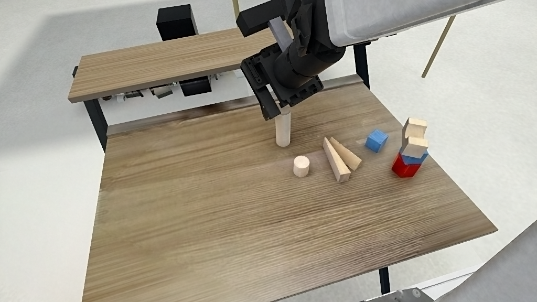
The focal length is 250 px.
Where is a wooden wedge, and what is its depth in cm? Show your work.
Pixel: (338, 164)
Edge pixels: (329, 141), (345, 180)
Size in the image = √((345 − 329)² + (180 − 141)²) = 42 px
Physical size ≈ 8.2 cm
Depth = focal length × physical size ÷ size in the image = 250 × 8.2 ÷ 42 = 48.8 cm
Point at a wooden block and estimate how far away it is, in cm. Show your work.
Pixel: (411, 127)
Edge pixels: (414, 157), (415, 118)
Size in the image = √((415 − 414)² + (157 − 118)²) = 39 px
Physical size ≈ 6.7 cm
Depth = focal length × physical size ÷ size in the image = 250 × 6.7 ÷ 39 = 42.9 cm
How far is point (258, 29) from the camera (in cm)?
37.4
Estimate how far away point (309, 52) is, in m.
0.283
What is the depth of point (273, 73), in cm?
39.3
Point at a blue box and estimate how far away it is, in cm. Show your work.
Pixel: (374, 145)
Edge pixels: (371, 149), (381, 131)
Size in the image = √((381 − 371)² + (149 − 131)²) = 21 px
Physical size ≈ 4.1 cm
Depth = focal length × physical size ÷ size in the image = 250 × 4.1 ÷ 21 = 48.8 cm
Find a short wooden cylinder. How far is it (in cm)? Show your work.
Pixel: (303, 165)
Edge pixels: (301, 155), (301, 176)
Size in the image = 176 − 155 = 21 px
Physical size ≈ 3.9 cm
Depth = focal length × physical size ÷ size in the image = 250 × 3.9 ÷ 21 = 46.4 cm
